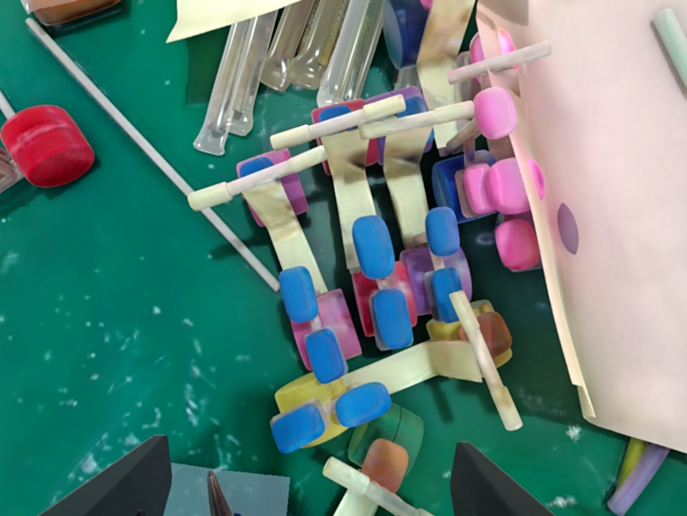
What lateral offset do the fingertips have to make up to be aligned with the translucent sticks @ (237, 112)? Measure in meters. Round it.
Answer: 0.04 to the left
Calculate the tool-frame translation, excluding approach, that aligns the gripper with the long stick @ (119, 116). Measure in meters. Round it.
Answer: 0.11 to the left, then 0.07 up
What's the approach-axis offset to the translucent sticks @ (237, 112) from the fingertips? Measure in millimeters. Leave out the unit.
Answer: 163
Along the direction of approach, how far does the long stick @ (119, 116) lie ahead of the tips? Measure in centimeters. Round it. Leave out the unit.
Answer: 16
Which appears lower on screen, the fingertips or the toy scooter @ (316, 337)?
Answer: the fingertips
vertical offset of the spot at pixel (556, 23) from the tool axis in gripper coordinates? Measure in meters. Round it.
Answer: 0.11 up
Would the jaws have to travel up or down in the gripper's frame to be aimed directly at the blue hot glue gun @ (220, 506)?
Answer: down
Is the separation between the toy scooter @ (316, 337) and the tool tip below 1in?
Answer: no
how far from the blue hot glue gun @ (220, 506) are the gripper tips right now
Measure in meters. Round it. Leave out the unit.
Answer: 0.13
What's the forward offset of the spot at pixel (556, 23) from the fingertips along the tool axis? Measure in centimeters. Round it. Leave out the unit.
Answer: 17
